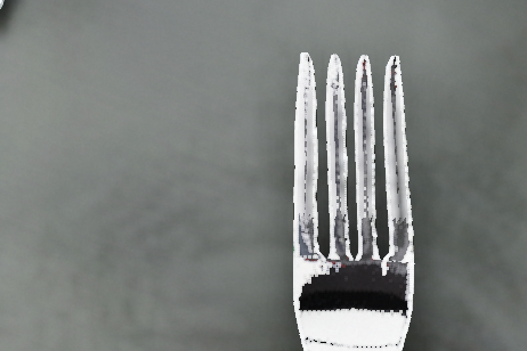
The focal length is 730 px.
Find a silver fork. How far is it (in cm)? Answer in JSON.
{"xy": [343, 340], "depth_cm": 13.8}
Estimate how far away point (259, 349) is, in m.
0.170
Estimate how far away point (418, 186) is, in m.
0.172
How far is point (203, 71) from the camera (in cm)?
17.3
